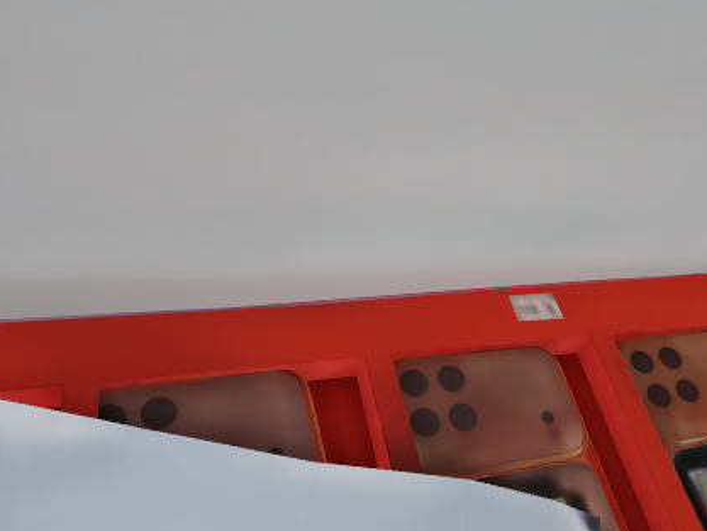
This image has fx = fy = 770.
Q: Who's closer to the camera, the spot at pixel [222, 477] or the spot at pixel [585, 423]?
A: The spot at pixel [222, 477]
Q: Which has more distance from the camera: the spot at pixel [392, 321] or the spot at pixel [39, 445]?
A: The spot at pixel [392, 321]
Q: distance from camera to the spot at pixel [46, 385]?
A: 10.2 inches
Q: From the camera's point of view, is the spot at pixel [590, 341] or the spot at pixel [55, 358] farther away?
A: The spot at pixel [590, 341]
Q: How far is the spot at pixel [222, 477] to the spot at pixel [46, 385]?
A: 2.5 inches
